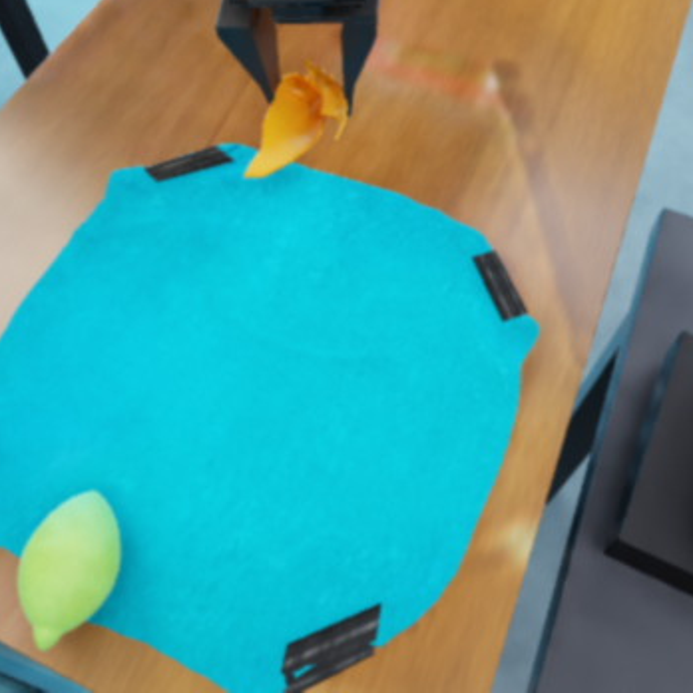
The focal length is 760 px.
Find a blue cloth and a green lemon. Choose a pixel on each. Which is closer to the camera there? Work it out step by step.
Blue cloth: pixel (265, 329), depth ≈ 47.8 cm
Green lemon: pixel (80, 566), depth ≈ 36.2 cm
Depths: 36.2 < 47.8
Closer: green lemon
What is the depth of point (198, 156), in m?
0.55
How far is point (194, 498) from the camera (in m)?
0.42
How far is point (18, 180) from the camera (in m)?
0.55
